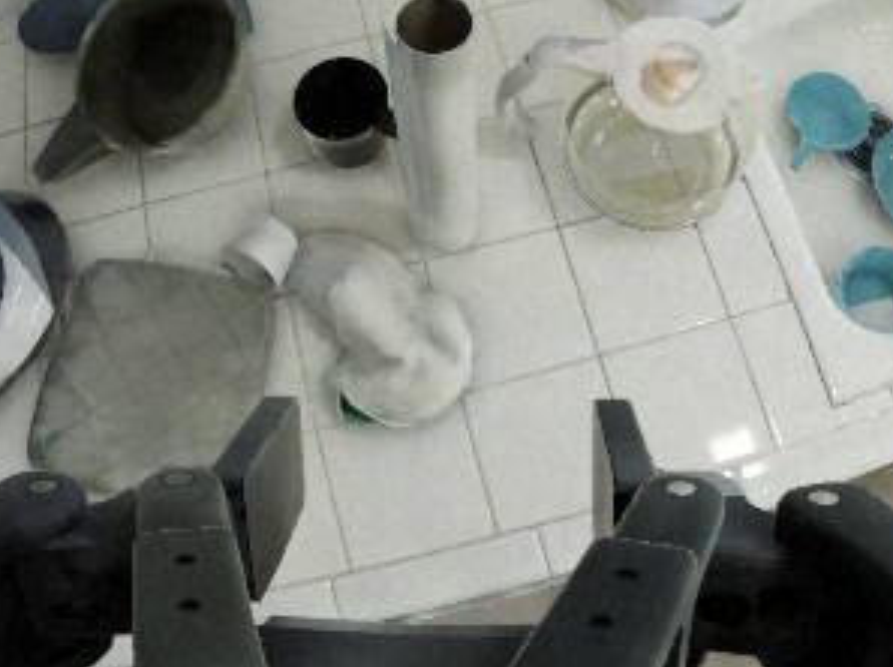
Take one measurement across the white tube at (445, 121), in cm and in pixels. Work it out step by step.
True span ≈ 4.7 cm
Edges: (396, 121), (474, 121)
Span in pixels = 474 - 396 = 78 px
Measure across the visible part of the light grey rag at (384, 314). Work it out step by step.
True span ≈ 15.8 cm
Edges: (359, 234), (419, 423)
Span in pixels = √((419 - 359)² + (423 - 234)²) = 198 px
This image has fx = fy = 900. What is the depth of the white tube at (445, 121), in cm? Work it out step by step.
Distance = focal length × true span / span in pixels = 900 × 4.7 / 78 = 54.2 cm
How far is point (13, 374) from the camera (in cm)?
64.8
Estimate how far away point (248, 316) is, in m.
0.680
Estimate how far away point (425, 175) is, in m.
0.595
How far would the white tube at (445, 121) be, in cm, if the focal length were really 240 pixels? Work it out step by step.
Distance = focal length × true span / span in pixels = 240 × 4.7 / 78 = 14.5 cm
